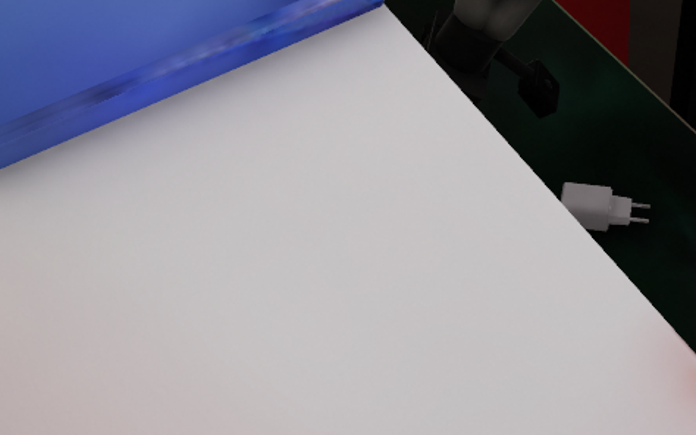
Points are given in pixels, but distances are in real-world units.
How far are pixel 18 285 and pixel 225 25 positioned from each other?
0.21 metres

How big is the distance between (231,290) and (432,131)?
0.15 meters

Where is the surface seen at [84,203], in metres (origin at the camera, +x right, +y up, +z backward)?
(-0.145, 0.008, -0.611)

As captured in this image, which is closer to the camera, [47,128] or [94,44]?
[47,128]

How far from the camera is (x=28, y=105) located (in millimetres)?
662

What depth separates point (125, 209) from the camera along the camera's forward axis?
0.60 metres

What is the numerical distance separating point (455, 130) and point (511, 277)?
106 millimetres

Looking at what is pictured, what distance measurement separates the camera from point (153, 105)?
655 millimetres

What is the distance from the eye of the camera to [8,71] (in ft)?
2.25

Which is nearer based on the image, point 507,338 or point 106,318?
point 507,338

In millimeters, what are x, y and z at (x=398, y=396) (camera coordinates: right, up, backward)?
(23, -82, -509)

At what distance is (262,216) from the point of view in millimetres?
589

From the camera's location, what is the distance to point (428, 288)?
21.44 inches

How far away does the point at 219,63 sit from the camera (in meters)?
0.65

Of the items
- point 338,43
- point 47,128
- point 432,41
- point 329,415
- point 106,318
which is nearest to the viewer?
point 329,415

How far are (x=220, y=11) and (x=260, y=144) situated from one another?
0.396ft

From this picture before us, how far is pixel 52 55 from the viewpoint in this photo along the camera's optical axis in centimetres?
68.9

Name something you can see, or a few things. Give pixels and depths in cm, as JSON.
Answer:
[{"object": "white charger", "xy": [605, 209], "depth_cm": 108.9}]
